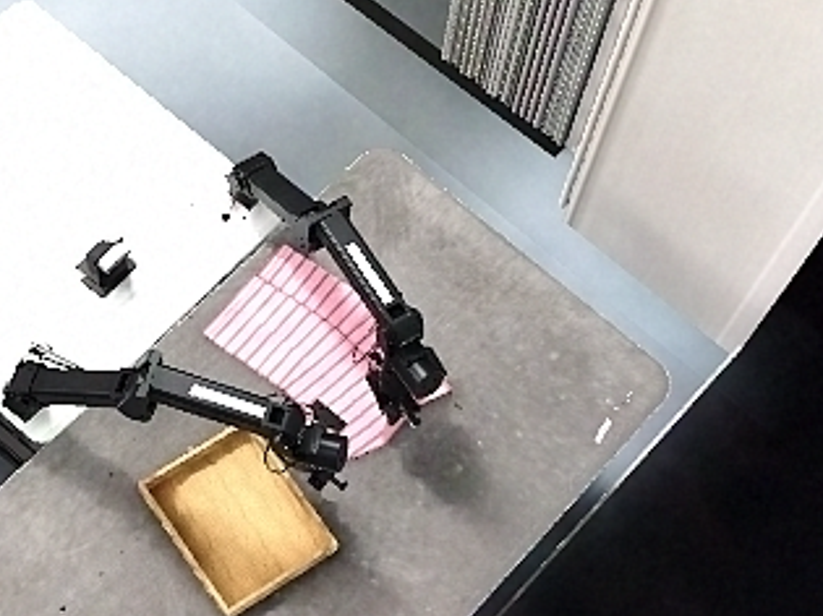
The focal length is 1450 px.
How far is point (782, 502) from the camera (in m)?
3.50
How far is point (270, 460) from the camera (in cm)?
262.1
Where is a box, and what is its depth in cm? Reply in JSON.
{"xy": [233, 486], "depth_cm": 261.0}
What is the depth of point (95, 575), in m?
2.54
